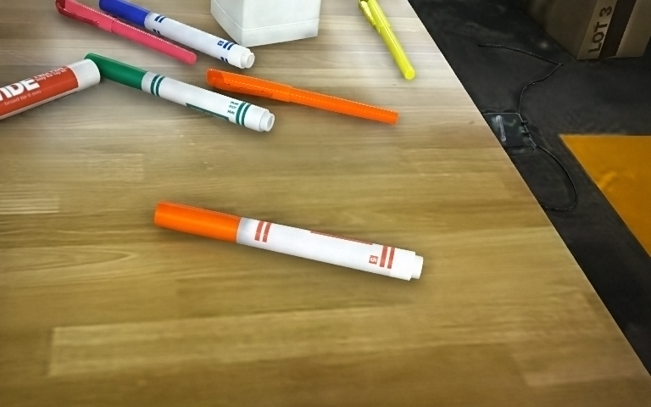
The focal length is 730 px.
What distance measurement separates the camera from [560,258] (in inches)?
15.81

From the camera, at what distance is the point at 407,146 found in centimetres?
47.4

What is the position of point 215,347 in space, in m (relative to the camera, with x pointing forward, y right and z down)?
(0.326, -0.049, 0.064)

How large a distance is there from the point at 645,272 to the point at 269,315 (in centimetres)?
143.8

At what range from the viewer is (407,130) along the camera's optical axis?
489 mm

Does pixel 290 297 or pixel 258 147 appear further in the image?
pixel 258 147

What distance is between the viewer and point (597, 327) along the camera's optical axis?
0.362 meters

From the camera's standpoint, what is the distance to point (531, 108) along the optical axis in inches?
82.79

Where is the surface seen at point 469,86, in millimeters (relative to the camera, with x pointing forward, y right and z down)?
(2166, 429, -348)

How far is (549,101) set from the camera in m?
2.152

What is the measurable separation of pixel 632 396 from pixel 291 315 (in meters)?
0.161

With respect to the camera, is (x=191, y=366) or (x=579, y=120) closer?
(x=191, y=366)

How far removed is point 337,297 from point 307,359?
43 millimetres

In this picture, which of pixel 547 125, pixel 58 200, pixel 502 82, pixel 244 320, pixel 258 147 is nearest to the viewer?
pixel 244 320

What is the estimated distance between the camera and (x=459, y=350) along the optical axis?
34.0 cm

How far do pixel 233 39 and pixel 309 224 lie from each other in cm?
22.5

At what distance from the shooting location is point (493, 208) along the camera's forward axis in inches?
16.97
